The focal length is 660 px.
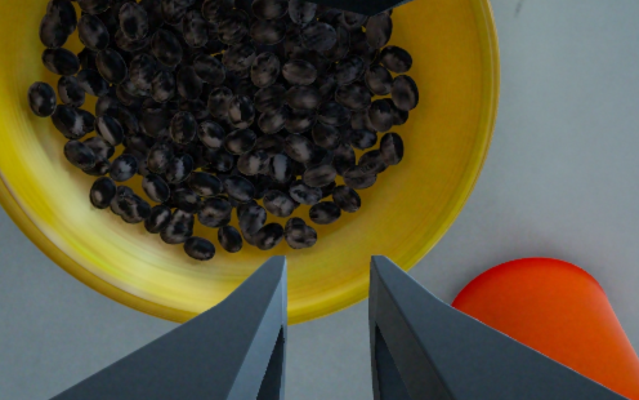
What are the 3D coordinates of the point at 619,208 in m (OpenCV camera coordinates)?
(0.116, 0.003, 0.257)

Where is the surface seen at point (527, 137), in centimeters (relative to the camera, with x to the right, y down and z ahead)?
(7.6, -2.3, 24.4)

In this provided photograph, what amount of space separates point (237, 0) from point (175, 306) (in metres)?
0.098

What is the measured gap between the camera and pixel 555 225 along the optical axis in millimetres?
260

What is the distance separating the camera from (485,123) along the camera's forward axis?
188mm

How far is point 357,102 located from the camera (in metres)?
0.207

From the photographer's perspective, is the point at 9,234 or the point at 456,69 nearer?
the point at 456,69

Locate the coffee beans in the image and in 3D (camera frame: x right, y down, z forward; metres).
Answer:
(268, 83), at (-0.016, -0.036, 0.203)

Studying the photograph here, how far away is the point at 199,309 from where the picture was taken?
218 millimetres

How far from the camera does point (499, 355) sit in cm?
7.6

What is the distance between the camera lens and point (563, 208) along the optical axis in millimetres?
257

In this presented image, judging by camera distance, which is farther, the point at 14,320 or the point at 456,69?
the point at 14,320

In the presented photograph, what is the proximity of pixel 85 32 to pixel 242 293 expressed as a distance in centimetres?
12.6

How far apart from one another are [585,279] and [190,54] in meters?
0.172

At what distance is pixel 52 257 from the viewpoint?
0.206 meters

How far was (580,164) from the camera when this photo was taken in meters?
0.249

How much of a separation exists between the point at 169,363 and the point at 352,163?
0.149 metres

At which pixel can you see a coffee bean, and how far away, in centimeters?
(99, 89), 20.5 centimeters

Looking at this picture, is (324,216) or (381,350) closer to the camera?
(381,350)
